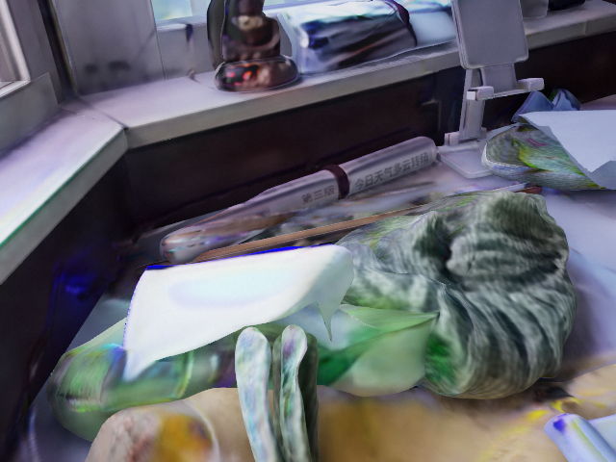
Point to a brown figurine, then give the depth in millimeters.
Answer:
(247, 46), 478 millimeters

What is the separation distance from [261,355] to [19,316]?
0.164 m

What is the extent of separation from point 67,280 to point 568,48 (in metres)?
0.589

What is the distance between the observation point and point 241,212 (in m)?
0.448

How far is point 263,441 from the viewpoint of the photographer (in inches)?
7.88

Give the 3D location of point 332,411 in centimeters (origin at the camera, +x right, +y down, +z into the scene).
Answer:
(1.1, 7.9, 24.3)

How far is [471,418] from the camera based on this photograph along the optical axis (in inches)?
10.94

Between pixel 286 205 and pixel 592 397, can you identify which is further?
pixel 286 205

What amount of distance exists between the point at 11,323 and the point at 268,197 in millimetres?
227

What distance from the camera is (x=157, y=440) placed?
21.5 centimetres

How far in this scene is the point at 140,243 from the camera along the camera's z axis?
0.459 metres

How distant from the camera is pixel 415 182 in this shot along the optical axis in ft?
1.728

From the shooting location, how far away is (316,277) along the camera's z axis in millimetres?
230

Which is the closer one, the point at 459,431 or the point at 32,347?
the point at 459,431

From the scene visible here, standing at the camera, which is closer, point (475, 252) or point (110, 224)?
point (475, 252)

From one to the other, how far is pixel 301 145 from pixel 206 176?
0.095 meters

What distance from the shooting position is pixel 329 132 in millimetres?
529

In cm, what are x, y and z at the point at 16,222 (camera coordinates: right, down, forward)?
(-14.8, -0.4, 28.4)

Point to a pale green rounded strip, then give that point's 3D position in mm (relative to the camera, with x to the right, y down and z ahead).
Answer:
(291,414), at (-6, 65, 199)

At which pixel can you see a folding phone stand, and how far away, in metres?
[486, 40], 0.486 metres

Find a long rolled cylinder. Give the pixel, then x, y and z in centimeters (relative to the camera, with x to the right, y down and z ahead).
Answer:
(346, 183), at (3.4, -4.3, 49.8)
